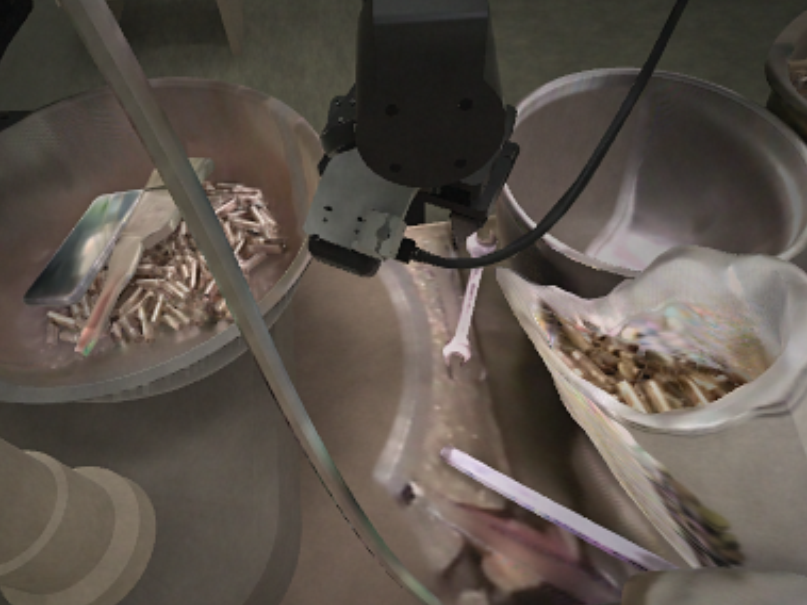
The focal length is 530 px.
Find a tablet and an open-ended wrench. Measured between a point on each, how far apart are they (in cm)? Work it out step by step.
Tablet: pixel (84, 256), depth ≈ 49.2 cm
Open-ended wrench: pixel (463, 324), depth ≈ 50.7 cm
Gap across the image ≈ 35.9 cm
Depth gap = 50.7 - 49.2 = 1.5 cm
Total distance = √(gap across the image² + depth gap²) = √(35.9² + 1.5²) = 35.9 cm
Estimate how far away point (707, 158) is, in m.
0.483
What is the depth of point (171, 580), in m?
0.365
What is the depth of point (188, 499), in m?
0.394
